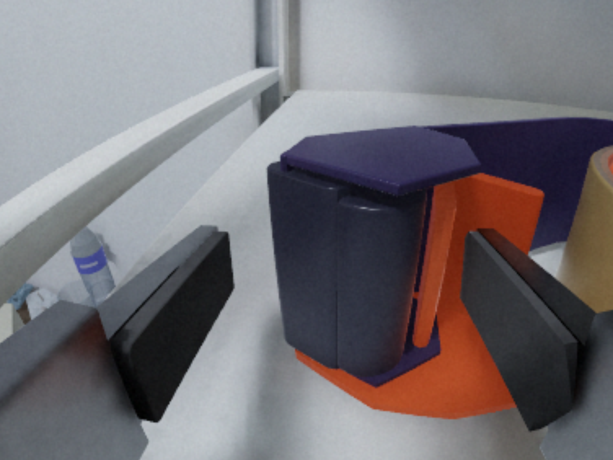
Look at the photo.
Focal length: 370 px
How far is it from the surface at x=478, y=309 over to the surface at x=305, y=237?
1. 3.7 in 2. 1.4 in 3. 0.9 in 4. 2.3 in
2
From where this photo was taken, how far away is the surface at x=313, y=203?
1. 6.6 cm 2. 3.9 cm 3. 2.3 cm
1
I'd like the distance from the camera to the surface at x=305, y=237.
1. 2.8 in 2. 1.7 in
1
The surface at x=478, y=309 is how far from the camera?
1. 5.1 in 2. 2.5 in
2
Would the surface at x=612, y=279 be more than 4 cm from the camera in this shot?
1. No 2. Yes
2
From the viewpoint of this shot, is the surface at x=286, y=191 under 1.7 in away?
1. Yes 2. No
2
